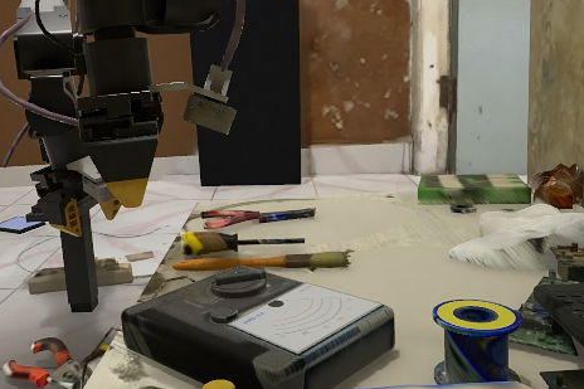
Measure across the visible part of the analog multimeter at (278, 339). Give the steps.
Physical size: about 17.1 cm
Opposite edges: (143, 301), (368, 364)
Apparent size = sqrt((368 - 143)^2 + (364 - 301)^2) = 234 px
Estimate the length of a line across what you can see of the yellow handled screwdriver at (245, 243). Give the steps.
Physical size: about 13.5 cm
Opposite edges: (181, 243), (299, 243)
Apparent size = 299 - 181 = 118 px
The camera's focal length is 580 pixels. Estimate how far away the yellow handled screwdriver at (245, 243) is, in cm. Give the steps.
Depth = focal length * physical size / apparent size = 580 * 13.5 / 118 = 66.4 cm
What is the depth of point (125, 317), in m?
0.433
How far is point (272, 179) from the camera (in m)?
1.845
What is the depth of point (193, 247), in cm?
65.9
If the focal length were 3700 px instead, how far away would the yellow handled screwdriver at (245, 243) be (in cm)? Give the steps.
Depth = focal length * physical size / apparent size = 3700 * 13.5 / 118 = 423.3 cm
